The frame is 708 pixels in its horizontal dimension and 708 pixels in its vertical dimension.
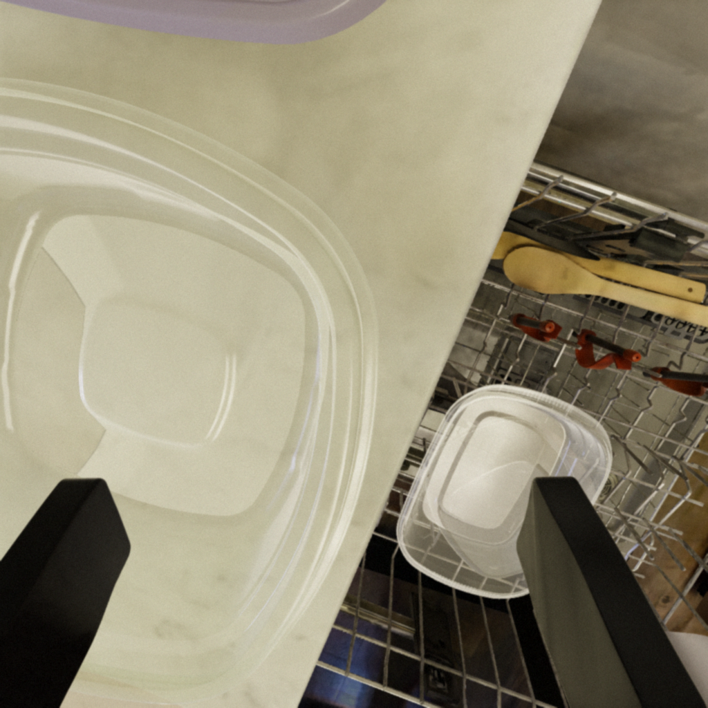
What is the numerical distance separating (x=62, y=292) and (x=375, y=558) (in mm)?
1105

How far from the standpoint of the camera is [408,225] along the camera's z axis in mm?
156

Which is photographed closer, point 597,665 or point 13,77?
point 597,665

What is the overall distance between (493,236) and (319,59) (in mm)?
83

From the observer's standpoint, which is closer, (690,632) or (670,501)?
(670,501)

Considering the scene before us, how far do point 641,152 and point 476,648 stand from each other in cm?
130.5

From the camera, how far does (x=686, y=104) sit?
41.5cm

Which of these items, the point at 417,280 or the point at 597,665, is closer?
the point at 597,665

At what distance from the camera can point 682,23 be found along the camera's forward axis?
31.5cm

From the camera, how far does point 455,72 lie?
0.144 metres

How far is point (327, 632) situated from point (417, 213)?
18.2 centimetres

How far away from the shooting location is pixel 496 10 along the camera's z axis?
0.139 metres

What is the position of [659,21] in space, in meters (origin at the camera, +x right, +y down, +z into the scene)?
(0.220, -0.240, 0.321)

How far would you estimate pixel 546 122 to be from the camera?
5.68 inches

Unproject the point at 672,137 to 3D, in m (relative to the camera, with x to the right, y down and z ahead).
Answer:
(0.350, -0.238, 0.490)

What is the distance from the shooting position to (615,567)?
2.53 inches

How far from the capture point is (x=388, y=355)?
0.167 metres

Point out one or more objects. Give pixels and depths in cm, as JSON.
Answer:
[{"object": "clear container", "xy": [462, 529], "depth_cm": 49.3}, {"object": "wooden utensil", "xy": [527, 272], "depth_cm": 50.4}, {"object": "clear lunch box", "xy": [504, 445], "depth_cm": 45.9}, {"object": "dishwasher rack", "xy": [446, 386], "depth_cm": 59.3}]
